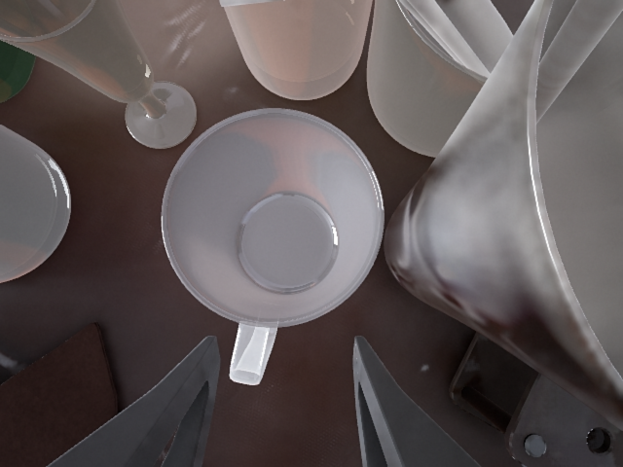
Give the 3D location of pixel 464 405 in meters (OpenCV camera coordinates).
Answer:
(0.081, 0.091, 0.191)

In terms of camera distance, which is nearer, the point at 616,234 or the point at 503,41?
the point at 616,234

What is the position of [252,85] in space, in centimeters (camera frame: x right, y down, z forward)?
(-3.6, -9.0, 22.0)

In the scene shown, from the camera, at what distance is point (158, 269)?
204 mm

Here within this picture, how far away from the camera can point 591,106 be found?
107 millimetres

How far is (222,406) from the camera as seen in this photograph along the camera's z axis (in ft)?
0.639

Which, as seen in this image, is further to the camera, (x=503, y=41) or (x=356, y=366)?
(x=503, y=41)

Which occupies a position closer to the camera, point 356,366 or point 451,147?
point 451,147

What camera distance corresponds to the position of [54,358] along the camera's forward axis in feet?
0.625

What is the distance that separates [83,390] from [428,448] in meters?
0.187

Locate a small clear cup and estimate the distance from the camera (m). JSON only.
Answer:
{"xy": [269, 210], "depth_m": 0.205}

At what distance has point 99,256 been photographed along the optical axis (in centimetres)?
20.5

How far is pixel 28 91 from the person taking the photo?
0.218 m

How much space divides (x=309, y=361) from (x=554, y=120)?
0.512 ft

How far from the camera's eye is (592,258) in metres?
0.133

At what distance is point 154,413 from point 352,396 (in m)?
0.134

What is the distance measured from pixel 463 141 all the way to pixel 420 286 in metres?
0.077

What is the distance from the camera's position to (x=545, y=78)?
2.53 inches
